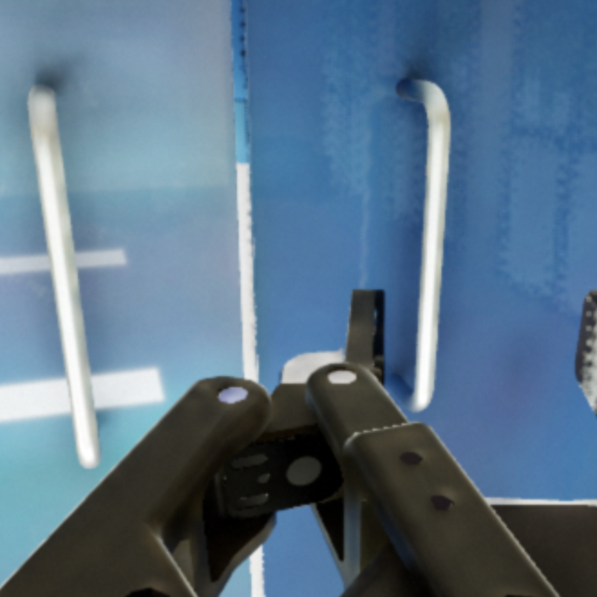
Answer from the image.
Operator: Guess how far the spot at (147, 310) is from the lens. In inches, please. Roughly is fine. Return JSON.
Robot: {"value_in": 9}
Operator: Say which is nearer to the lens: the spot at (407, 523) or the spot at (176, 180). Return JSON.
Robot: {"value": "spot at (407, 523)"}
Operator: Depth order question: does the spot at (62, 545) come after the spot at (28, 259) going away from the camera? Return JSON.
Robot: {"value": false}
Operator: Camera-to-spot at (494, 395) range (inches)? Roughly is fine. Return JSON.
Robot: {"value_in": 11}
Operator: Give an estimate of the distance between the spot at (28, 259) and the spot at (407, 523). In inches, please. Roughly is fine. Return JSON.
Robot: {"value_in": 7}
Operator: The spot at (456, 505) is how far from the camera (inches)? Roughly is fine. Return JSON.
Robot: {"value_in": 3}
